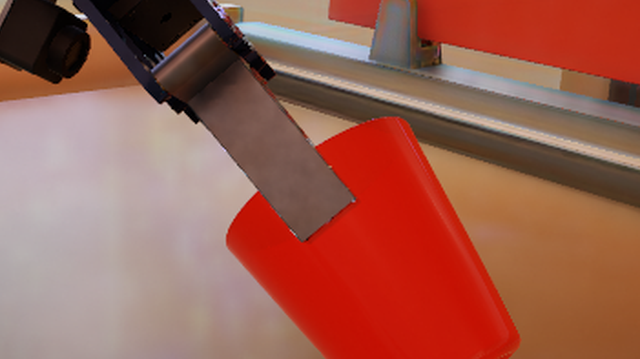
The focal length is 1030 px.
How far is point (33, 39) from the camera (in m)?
0.34
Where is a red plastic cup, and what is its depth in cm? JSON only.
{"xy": [436, 296], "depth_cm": 32.1}
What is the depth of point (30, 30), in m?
0.34
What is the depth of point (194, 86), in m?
0.32
